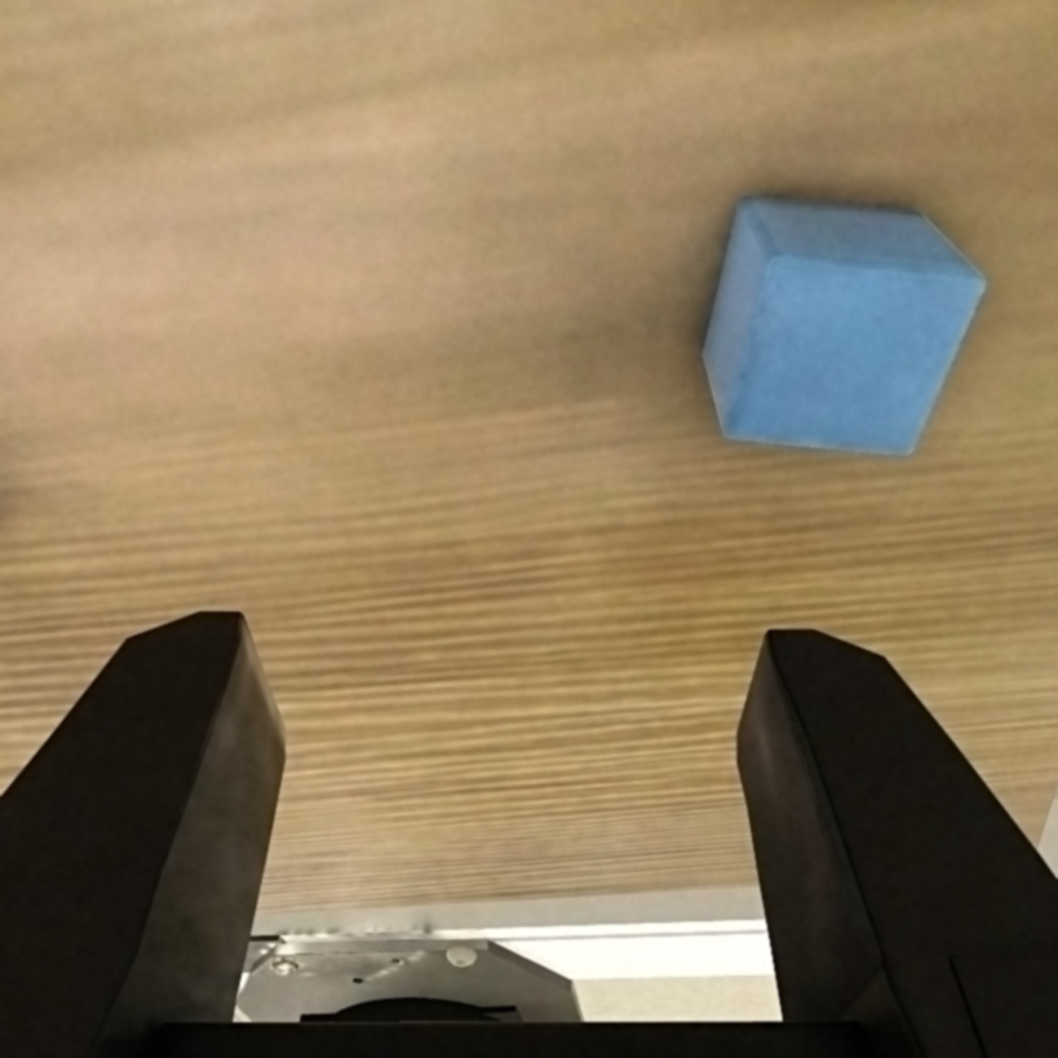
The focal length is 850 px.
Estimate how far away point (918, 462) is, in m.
0.16
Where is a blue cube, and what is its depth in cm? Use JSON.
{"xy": [810, 276], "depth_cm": 11.2}
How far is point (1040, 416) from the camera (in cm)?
15.5
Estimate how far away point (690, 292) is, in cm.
14.3
